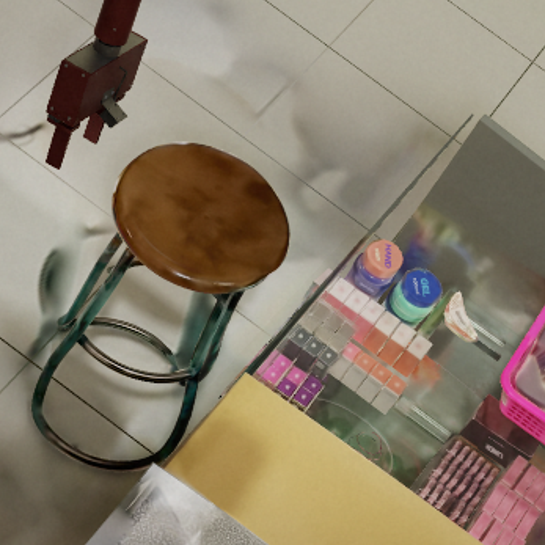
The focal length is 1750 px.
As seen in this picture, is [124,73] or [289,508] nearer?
[289,508]

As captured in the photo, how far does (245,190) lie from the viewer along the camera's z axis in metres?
2.813

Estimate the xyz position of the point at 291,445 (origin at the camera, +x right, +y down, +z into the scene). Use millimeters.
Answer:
(24, 223, 2266)

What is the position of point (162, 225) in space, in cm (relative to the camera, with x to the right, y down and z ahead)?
(-17.0, -7.3, 271.3)

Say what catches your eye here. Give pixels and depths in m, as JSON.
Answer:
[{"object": "round wooden stool", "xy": [178, 226], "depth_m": 2.721}]

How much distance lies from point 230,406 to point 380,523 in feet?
0.805

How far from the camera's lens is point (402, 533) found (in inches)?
88.57

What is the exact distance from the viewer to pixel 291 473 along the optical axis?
7.353 ft

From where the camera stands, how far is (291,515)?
2206 mm

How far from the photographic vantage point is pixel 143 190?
107.86 inches

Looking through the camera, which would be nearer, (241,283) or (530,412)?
(530,412)

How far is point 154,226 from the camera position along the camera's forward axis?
270.7 centimetres

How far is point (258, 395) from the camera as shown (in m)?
2.292

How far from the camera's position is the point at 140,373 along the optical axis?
294.7 centimetres

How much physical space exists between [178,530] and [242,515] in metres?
0.090

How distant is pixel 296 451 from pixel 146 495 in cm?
22.0

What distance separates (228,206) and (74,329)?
1.223 ft

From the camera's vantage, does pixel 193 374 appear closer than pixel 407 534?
No
